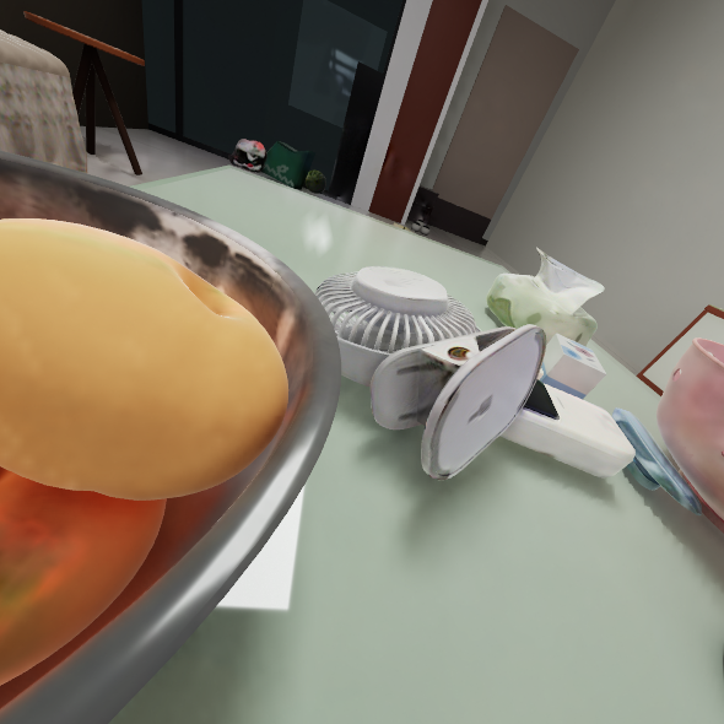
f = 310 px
1. depth of the point at x=69, y=298
Answer in a sentence.
The point at x=69, y=298 sits about 0.059 m away.
2. How much distance separates the camera from the small white fan located at x=405, y=356? Tell me briefly.
Around 0.184 m.
3. Compute the depth of the blue stapler located at x=648, y=475 in camera coordinates. Answer in a sentence.
The blue stapler located at x=648, y=475 sits about 0.255 m away.
4. How far away does the yellow peach located at x=160, y=377 sit from the point where this was shot? Answer in a sentence.
It's about 0.063 m away.
5. What's the distance to the point at x=718, y=516 from the camera position? Tell me briefly.
Close to 0.245 m.
